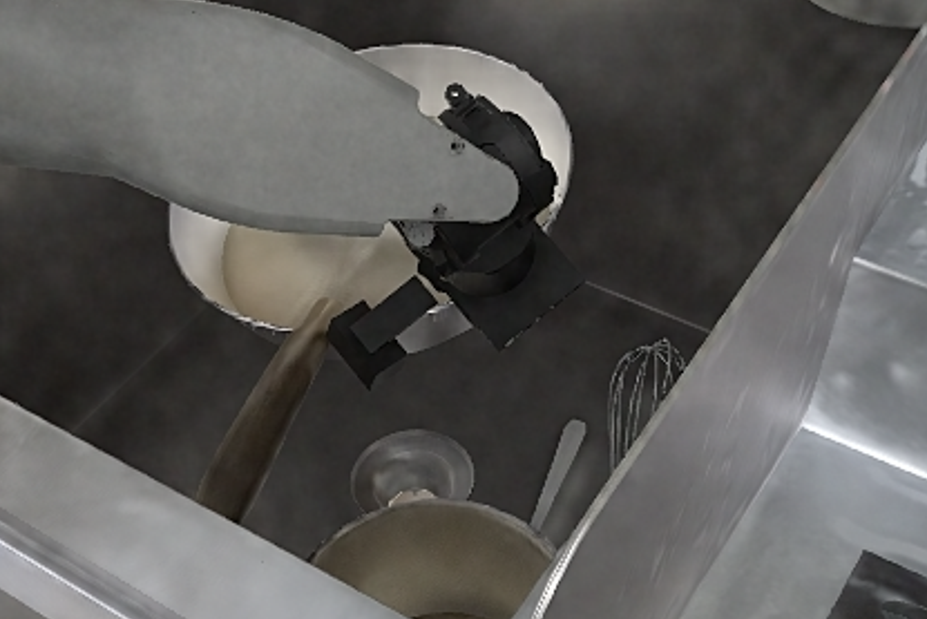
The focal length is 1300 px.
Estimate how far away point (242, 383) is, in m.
1.055
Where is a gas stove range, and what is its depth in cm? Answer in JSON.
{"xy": [854, 430], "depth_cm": 58.8}
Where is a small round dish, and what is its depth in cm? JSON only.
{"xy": [385, 463], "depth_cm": 101.3}
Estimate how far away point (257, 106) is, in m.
0.561
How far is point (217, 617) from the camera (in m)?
0.507
